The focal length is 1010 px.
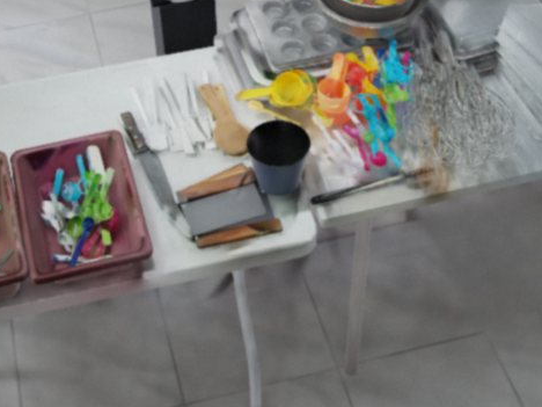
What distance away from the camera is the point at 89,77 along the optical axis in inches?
89.06

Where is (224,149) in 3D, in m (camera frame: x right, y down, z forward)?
(-0.097, -0.113, 2.085)

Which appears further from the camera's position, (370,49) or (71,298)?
(370,49)

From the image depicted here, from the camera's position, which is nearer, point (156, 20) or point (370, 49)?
point (370, 49)

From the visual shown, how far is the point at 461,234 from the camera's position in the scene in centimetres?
289.7

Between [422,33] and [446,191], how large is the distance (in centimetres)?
42.6

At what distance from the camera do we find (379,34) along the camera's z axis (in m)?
2.159

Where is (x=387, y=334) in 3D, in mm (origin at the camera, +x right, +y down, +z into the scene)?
(303, 341, 2688)

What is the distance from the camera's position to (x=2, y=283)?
179.2cm

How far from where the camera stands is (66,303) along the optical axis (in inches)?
74.87

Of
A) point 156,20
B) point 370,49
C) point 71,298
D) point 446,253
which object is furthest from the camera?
point 446,253

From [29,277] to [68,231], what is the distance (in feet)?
0.536

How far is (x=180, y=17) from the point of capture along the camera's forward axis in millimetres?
2461

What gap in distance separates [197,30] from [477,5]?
69.7 centimetres

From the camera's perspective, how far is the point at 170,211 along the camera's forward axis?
1.989m

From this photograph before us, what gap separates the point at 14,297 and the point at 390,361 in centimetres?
111.7

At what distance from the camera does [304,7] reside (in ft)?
7.619

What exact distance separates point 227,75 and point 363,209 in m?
0.463

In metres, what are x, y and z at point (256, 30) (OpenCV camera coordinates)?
(-0.032, -0.387, 2.245)

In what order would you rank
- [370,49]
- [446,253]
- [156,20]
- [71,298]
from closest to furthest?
[71,298], [370,49], [156,20], [446,253]

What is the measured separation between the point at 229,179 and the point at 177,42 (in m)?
0.630

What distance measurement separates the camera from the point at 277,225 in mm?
1970
